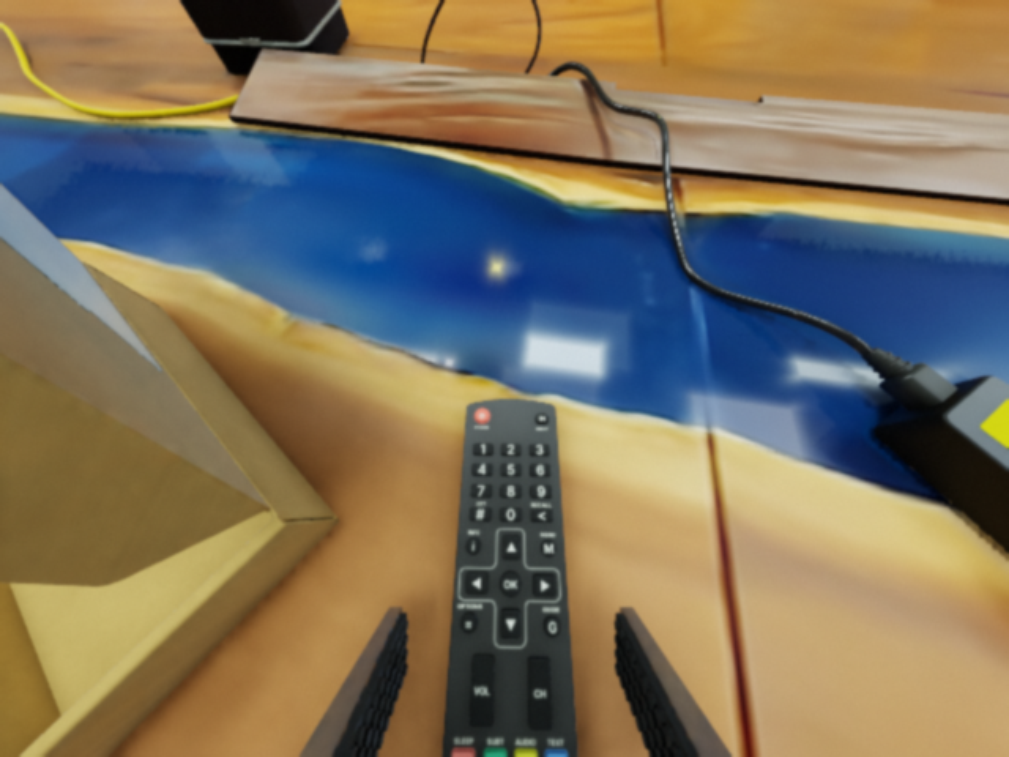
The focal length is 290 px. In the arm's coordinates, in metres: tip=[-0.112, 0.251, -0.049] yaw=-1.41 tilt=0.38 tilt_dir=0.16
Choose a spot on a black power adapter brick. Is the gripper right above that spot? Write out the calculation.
Black power adapter brick: pixel (938, 426)
Going straight down, the gripper lands at: (510, 615)
Gap right in the picture ≈ 0.209 m
Gap up in the picture ≈ 0.076 m
Picture right, in the arm's axes = (cos(yaw), sin(yaw)) = (cos(-1.41), sin(-1.41)) = (0.160, -0.987)
Picture up, in the arm's axes = (-sin(yaw), cos(yaw)) = (0.987, 0.160)
Move = gap right * picture right + gap up * picture up = 0.209 * (0.160, -0.987) + 0.076 * (0.987, 0.160) = (0.108, -0.194) m
Target = tip + move = (-0.112, 0.251) + (0.108, -0.194) = (-0.004, 0.057) m
Length of the move = sqrt(0.108^2 + (-0.194)^2) = 0.222 m
Lined up (within 0.02 m)? 0.222 >= 0.02, so no
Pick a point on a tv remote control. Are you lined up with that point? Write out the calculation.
Tv remote control: pixel (498, 497)
Going straight down, the gripper lands at: (510, 615)
Gap right in the picture ≈ -0.005 m
Gap up in the picture ≈ 0.044 m
Picture right, in the arm's axes = (cos(yaw), sin(yaw)) = (cos(-1.41), sin(-1.41)) = (0.160, -0.987)
Picture up, in the arm's axes = (-sin(yaw), cos(yaw)) = (0.987, 0.160)
Move = gap right * picture right + gap up * picture up = -0.005 * (0.160, -0.987) + 0.044 * (0.987, 0.160) = (0.043, 0.012) m
Target = tip + move = (-0.112, 0.251) + (0.043, 0.012) = (-0.069, 0.263) m
Length of the move = sqrt(0.043^2 + 0.012^2) = 0.045 m
Lined up (within 0.02 m)? 0.045 >= 0.02, so no
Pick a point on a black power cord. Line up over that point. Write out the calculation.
Black power cord: pixel (845, 336)
Going straight down, the gripper lands at: (510, 615)
Gap right in the picture ≈ 0.200 m
Gap up in the picture ≈ 0.133 m
Picture right, in the arm's axes = (cos(yaw), sin(yaw)) = (cos(-1.41), sin(-1.41)) = (0.160, -0.987)
Picture up, in the arm's axes = (-sin(yaw), cos(yaw)) = (0.987, 0.160)
Move = gap right * picture right + gap up * picture up = 0.200 * (0.160, -0.987) + 0.133 * (0.987, 0.160) = (0.163, -0.176) m
Target = tip + move = (-0.112, 0.251) + (0.163, -0.176) = (0.051, 0.075) m
Length of the move = sqrt(0.163^2 + (-0.176)^2) = 0.240 m
Lined up already (within 0.02 m)? 0.240 >= 0.02, so no
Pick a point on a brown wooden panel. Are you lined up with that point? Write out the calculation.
Brown wooden panel: pixel (418, 109)
Going straight down, the gripper lands at: (510, 615)
Gap right in the picture ≈ -0.087 m
Gap up in the picture ≈ 0.396 m
Picture right, in the arm's axes = (cos(yaw), sin(yaw)) = (cos(-1.41), sin(-1.41)) = (0.160, -0.987)
Picture up, in the arm's axes = (-sin(yaw), cos(yaw)) = (0.987, 0.160)
Move = gap right * picture right + gap up * picture up = -0.087 * (0.160, -0.987) + 0.396 * (0.987, 0.160) = (0.377, 0.149) m
Target = tip + move = (-0.112, 0.251) + (0.377, 0.149) = (0.265, 0.400) m
Length of the move = sqrt(0.377^2 + 0.149^2) = 0.405 m
Lined up (within 0.02 m)? 0.405 >= 0.02, so no
